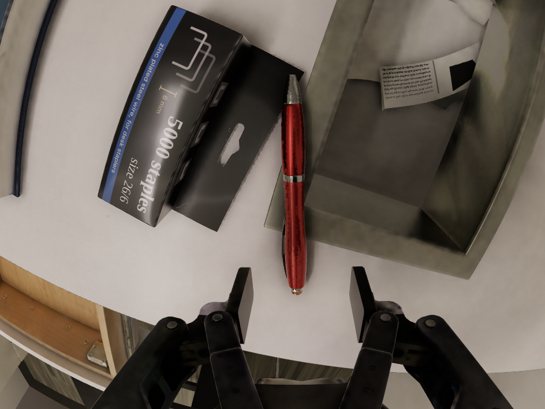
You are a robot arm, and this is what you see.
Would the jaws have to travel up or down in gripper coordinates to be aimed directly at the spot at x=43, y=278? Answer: Down.
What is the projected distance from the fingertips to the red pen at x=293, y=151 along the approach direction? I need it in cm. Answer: 1.6 cm.
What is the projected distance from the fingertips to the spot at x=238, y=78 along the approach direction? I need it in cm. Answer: 2.7 cm.
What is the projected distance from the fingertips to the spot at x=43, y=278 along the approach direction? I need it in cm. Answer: 2.2 cm.
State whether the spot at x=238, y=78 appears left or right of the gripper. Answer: Left.
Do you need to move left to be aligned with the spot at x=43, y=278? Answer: Yep.
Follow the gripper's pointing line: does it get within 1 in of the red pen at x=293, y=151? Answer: Nope.
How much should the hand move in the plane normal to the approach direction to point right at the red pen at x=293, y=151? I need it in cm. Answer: Left by 0.4 cm and up by 6.7 cm.
